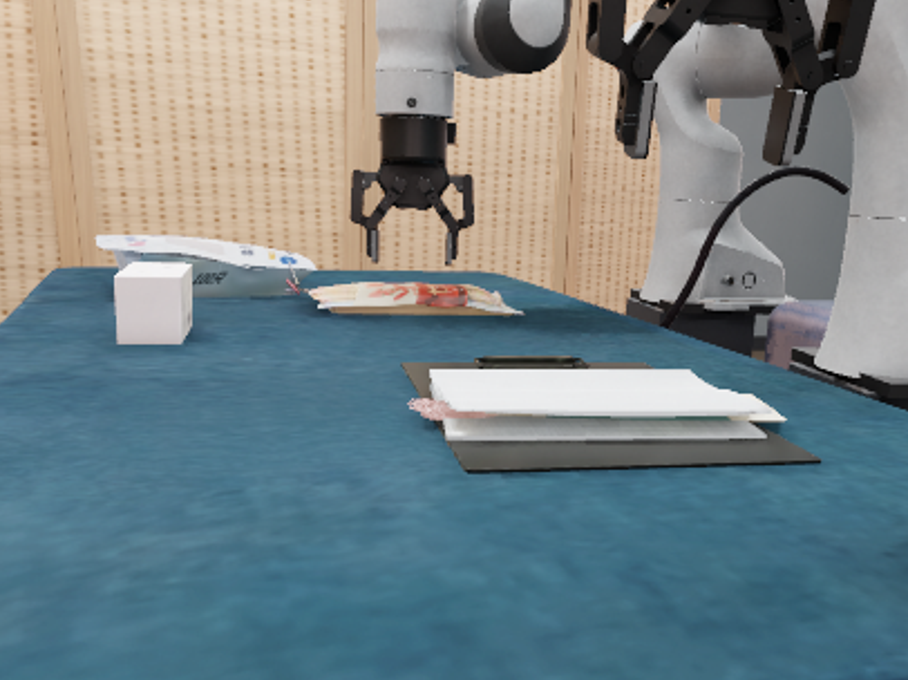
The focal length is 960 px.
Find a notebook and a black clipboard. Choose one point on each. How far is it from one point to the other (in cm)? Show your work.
Notebook: pixel (560, 397), depth ≈ 65.7 cm
Black clipboard: pixel (537, 455), depth ≈ 57.9 cm
Offset across the image ≈ 3.8 cm
Depth offset = 65.7 - 57.9 = 7.8 cm
Total distance = sqrt(offset across the image^2 + depth offset^2) = sqrt(3.8^2 + 7.8^2) = 8.7 cm
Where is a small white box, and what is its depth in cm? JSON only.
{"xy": [157, 289], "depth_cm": 87.6}
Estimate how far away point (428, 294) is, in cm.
114.4
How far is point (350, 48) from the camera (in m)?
1.903
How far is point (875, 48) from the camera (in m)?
0.806
